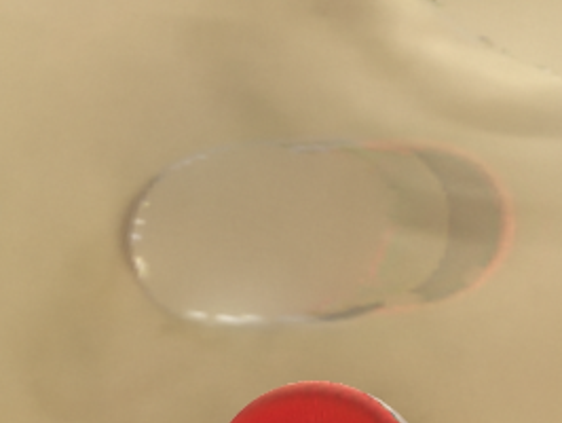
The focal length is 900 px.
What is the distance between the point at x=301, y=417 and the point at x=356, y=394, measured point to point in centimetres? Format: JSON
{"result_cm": 1.1}
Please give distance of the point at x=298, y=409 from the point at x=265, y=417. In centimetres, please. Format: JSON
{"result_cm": 0.6}
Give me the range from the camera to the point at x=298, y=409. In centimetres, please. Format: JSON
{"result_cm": 16.0}
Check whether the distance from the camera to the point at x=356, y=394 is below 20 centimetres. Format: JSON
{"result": true}
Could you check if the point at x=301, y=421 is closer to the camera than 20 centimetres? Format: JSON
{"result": true}
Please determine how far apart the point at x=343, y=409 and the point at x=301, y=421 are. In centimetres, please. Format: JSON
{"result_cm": 0.8}
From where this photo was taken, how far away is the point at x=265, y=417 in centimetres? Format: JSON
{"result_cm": 16.0}
